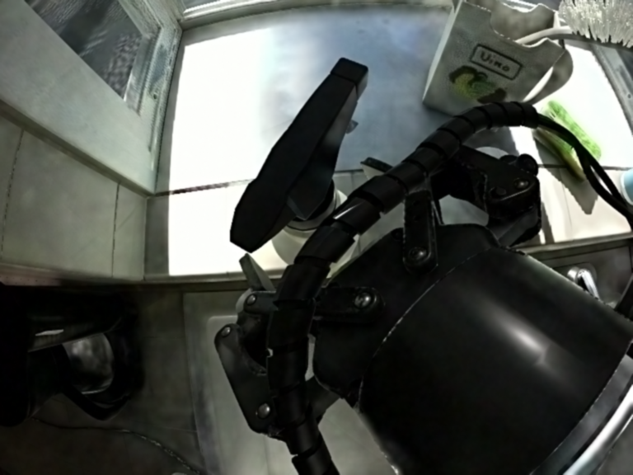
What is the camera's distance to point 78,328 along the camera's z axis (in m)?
0.291

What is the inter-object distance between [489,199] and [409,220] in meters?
0.033

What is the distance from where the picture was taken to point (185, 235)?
36.4cm

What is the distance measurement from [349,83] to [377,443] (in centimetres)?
12.5

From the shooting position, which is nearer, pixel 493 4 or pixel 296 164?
pixel 296 164

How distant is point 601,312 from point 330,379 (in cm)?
8.0

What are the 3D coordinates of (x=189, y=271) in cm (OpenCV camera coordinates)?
(-15.5, 4.2, 35.5)

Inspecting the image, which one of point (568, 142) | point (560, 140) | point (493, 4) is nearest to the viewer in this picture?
point (568, 142)

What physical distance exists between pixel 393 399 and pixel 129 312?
473 mm

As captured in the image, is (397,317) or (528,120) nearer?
(397,317)

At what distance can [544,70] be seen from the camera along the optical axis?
0.223 meters

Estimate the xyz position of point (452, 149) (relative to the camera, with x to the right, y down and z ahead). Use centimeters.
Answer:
(5.4, -3.5, 11.1)

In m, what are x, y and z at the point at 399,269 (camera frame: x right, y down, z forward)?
(0.030, 0.012, 0.110)

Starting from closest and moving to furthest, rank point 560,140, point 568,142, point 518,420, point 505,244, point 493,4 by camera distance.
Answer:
point 518,420 → point 505,244 → point 568,142 → point 493,4 → point 560,140

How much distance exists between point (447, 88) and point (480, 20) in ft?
0.380

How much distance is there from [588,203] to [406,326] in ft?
1.559

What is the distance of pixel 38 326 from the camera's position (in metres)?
0.221

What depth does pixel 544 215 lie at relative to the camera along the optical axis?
338 mm

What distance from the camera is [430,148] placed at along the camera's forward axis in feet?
0.361

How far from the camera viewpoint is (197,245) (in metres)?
0.361

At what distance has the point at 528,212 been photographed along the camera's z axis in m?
0.102

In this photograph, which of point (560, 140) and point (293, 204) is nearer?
point (293, 204)

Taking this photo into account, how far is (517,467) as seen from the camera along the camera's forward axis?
0.112ft
